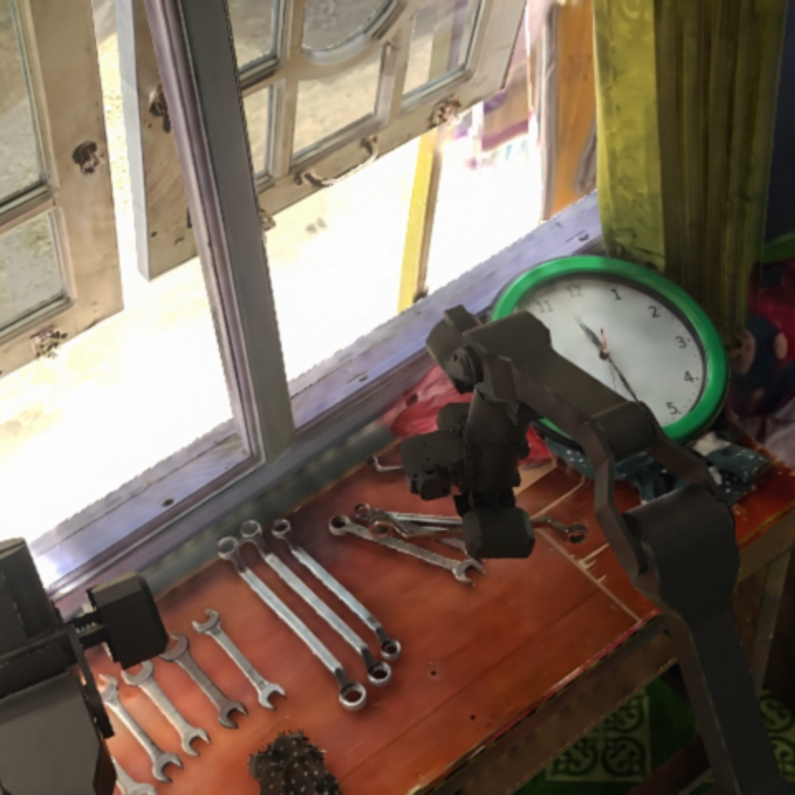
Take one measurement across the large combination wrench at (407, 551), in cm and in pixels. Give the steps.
Real span ≈ 15.6 cm
Edges: (328, 524), (466, 572)
Span in the image = √((466 − 328)² + (572 − 524)²) = 146 px
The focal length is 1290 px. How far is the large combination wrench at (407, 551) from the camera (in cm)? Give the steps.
Depth = focal length × real span / span in the image = 1290 × 15.6 / 146 = 137.8 cm
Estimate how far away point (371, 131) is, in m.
1.577
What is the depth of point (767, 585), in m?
1.491
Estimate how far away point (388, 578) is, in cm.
132.6
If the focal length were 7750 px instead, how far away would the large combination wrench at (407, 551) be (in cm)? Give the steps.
Depth = focal length × real span / span in the image = 7750 × 15.6 / 146 = 828.1 cm
